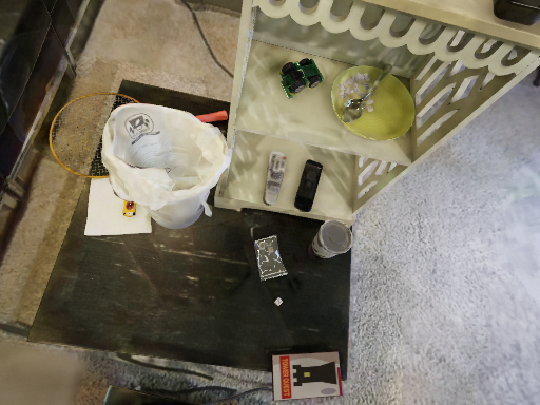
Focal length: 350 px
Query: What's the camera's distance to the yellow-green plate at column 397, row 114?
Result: about 0.751 meters
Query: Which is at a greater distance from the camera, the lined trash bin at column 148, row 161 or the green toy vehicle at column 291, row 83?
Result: the lined trash bin
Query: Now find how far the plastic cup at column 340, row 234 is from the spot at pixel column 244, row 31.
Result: about 0.572 meters
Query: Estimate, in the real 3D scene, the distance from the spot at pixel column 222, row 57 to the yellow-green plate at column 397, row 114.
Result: about 1.224 meters
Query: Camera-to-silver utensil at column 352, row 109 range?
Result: about 0.731 meters
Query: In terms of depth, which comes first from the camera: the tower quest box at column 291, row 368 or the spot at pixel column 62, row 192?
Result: the tower quest box at column 291, row 368
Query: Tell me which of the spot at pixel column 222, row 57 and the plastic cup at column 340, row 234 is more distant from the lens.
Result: the spot at pixel column 222, row 57
